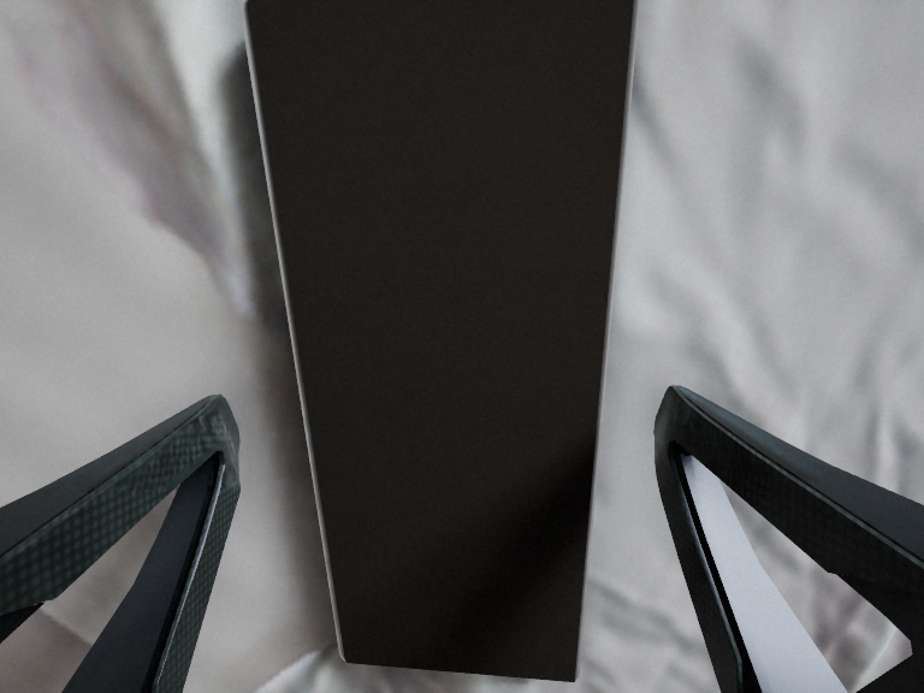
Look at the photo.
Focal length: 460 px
The distance from the gripper fingertips to the spot at pixel (x=497, y=267) is what?
Options: 0.074 m | 0.050 m | 0.034 m | 0.023 m
Answer: 0.034 m
Are you pointing at the spot at pixel (x=605, y=278) closely enough that the miss is under 0.02 m?
Options: Yes | No
Answer: No
left or right to line up w/ the spot at pixel (x=570, y=90)?
Options: right | left
Answer: right
